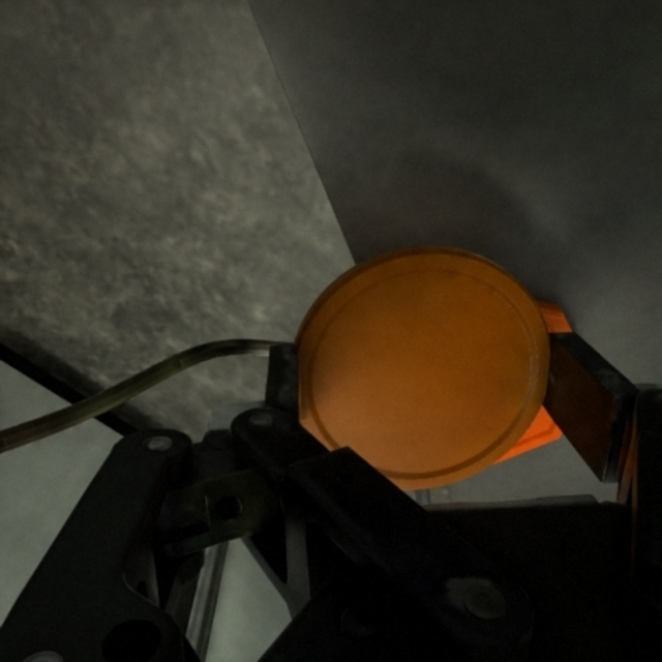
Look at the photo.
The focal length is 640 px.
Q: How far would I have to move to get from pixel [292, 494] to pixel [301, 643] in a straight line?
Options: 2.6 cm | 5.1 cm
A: 2.6 cm
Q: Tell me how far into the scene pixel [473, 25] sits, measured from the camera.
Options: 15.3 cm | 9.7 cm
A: 15.3 cm
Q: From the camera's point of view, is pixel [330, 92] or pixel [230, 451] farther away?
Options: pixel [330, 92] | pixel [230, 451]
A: pixel [330, 92]
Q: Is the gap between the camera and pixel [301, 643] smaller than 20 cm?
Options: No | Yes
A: Yes
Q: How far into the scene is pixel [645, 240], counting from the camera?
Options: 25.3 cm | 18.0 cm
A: 18.0 cm
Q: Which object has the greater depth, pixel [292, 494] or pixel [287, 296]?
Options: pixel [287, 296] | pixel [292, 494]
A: pixel [287, 296]
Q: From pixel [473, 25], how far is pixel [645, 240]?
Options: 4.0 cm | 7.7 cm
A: 7.7 cm
